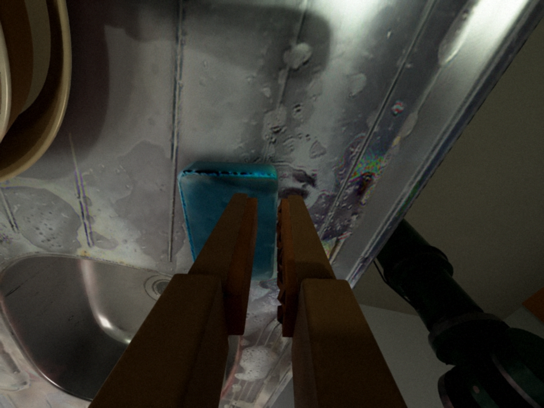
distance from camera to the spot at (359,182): 173 mm
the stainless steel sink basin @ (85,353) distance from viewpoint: 425 mm
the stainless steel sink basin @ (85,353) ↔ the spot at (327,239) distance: 559 mm
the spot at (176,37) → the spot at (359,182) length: 164 mm
